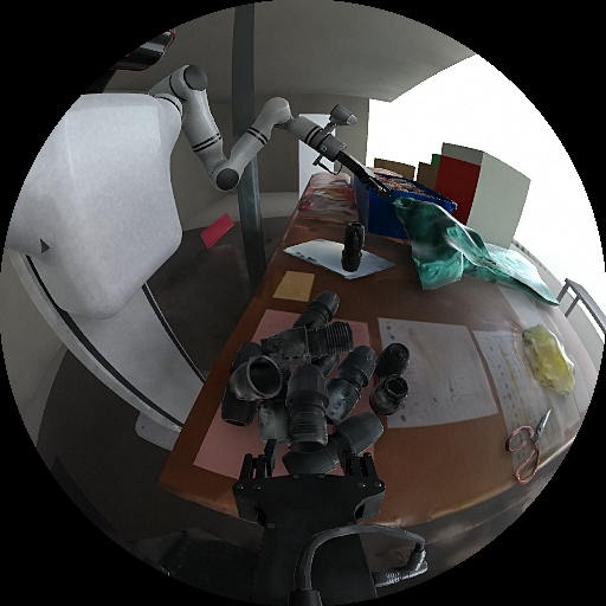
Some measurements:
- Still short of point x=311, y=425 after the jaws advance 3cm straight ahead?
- No.
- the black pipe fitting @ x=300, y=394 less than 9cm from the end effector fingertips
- Yes.
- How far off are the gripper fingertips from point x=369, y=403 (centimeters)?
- Around 13.4cm.
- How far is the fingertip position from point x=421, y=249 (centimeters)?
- Around 44.3cm.
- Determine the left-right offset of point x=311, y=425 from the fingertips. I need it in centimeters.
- Right by 0.4cm.
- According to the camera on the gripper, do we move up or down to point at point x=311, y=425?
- Up.
